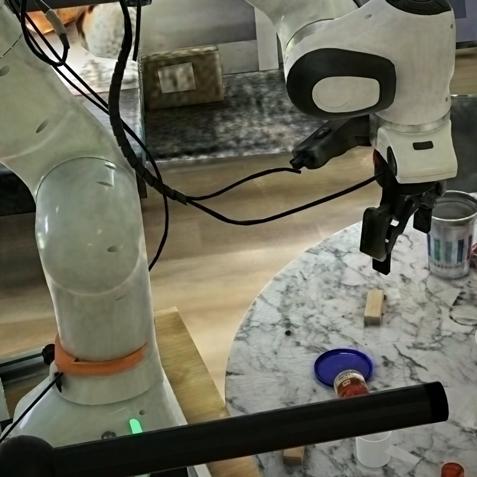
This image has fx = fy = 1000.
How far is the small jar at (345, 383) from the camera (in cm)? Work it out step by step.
True span ~ 4.4 cm
Edge pixels: (333, 386), (364, 379)
Apparent span = sqrt((364 - 333)**2 + (386 - 379)**2) = 32 px
Depth = focal length * true span / apparent span = 1000 * 4.4 / 32 = 137.5 cm
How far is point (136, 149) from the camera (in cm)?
292.5
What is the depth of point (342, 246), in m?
1.781
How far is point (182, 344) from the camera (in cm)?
149.0
